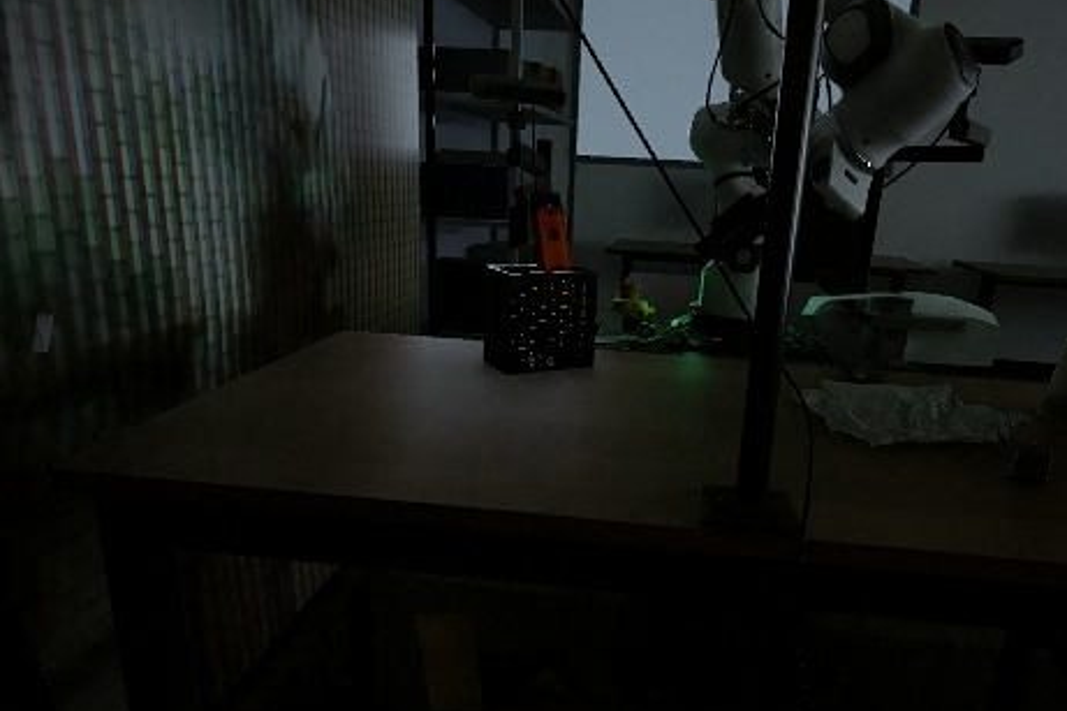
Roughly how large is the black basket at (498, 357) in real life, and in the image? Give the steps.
Actual size: about 15.5 cm
Edge pixels: (484, 319), (594, 319)
Size in pixels = 594 - 484 = 110 px
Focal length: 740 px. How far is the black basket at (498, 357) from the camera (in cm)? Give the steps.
Distance from the camera = focal length * actual size / size in pixels = 740 * 15.5 / 110 = 104.3 cm
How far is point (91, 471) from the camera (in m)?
0.633
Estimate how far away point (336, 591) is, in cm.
109.4
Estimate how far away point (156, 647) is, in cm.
68.6
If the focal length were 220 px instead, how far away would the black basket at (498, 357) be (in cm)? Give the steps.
Distance from the camera = focal length * actual size / size in pixels = 220 * 15.5 / 110 = 31.0 cm
